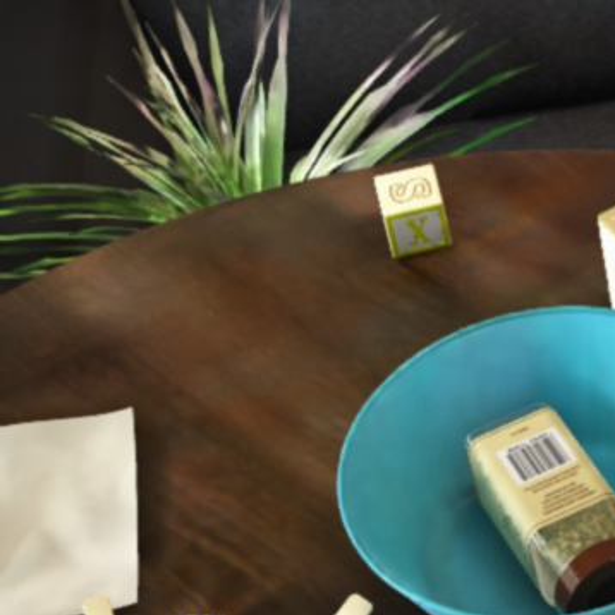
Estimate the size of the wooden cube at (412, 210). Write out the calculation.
Real size ~ 4.0 cm
Endpoints: (403, 170), (422, 250)
Size in the image = sqrt((422 - 403)**2 + (250 - 170)**2) = 82 px
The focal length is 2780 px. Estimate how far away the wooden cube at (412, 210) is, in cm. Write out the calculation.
Distance from the camera = focal length * real size / size in the image = 2780 * 4.0 / 82 = 135.6 cm
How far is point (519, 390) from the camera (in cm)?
122.5
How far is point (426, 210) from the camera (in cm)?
133.1
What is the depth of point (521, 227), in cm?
135.5
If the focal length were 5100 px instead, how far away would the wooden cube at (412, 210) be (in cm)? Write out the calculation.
Distance from the camera = focal length * real size / size in the image = 5100 * 4.0 / 82 = 248.8 cm
